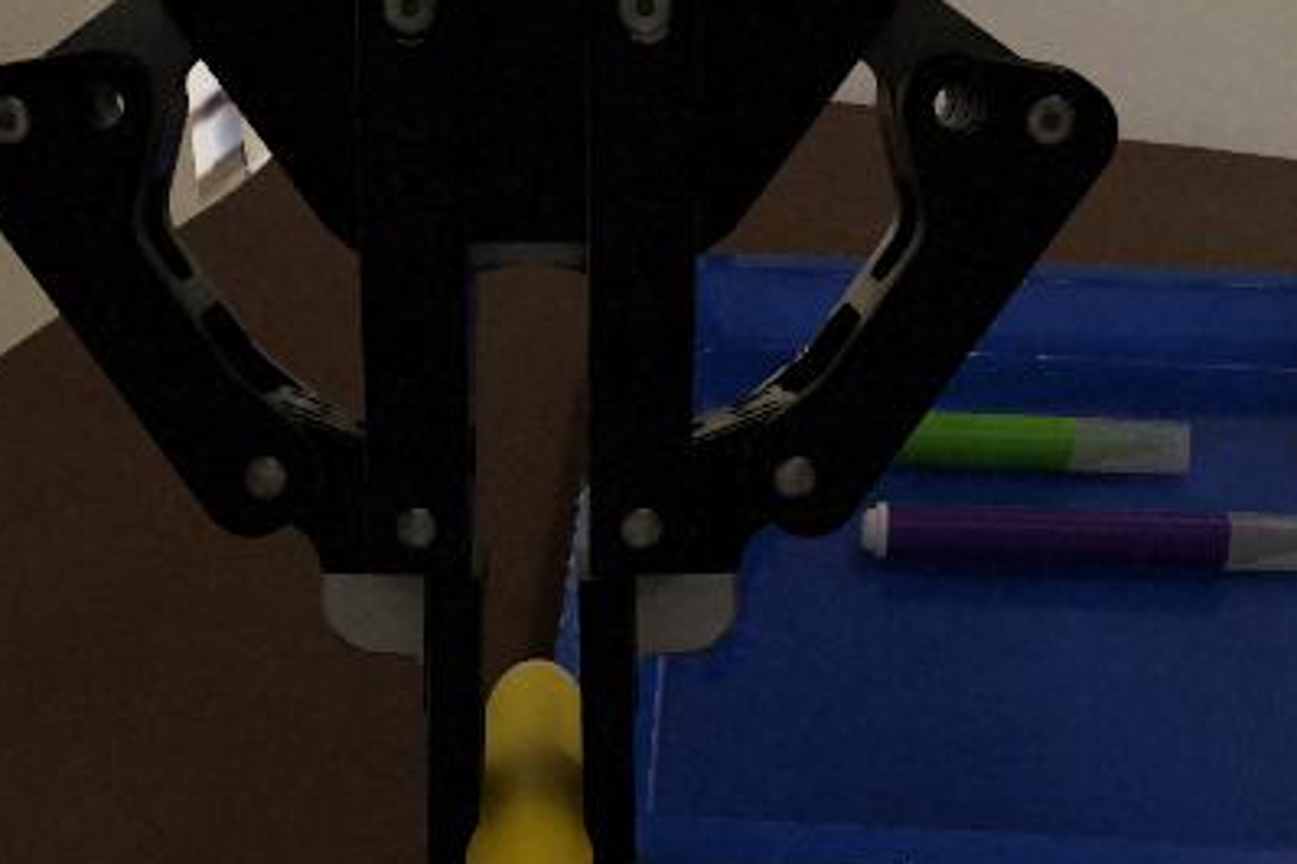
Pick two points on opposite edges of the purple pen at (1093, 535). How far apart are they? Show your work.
Real span ≈ 10.1 cm
Endpoints: (860, 529), (1231, 540)
Span in pixels = √((1231 − 860)² + (540 − 529)²) = 371 px
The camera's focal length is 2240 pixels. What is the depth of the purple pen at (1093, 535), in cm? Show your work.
Depth = focal length × real span / span in pixels = 2240 × 10.1 / 371 = 61.0 cm
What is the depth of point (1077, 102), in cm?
24.4
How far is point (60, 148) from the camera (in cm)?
24.5
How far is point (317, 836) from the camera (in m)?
0.533
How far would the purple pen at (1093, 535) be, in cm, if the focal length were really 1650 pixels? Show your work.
Depth = focal length × real span / span in pixels = 1650 × 10.1 / 371 = 44.9 cm
